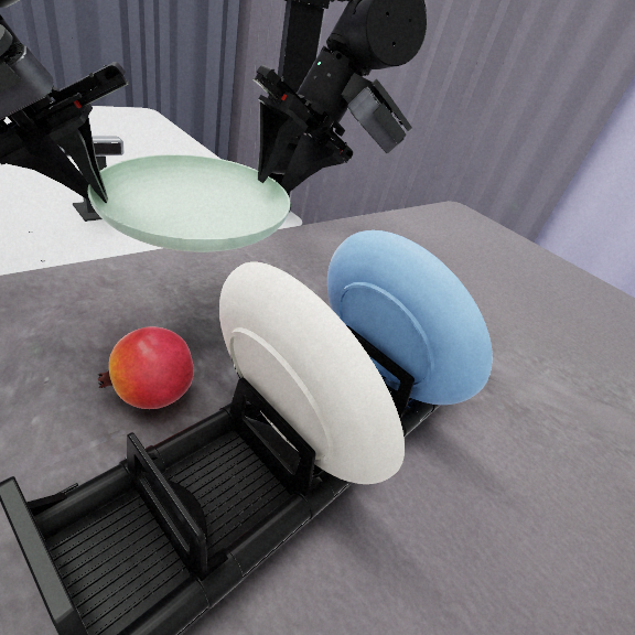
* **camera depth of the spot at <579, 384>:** 59.5 cm
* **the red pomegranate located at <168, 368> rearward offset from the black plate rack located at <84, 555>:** 8.1 cm
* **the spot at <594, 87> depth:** 124.2 cm
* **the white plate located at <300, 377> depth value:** 26.3 cm
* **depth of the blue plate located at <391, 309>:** 37.2 cm
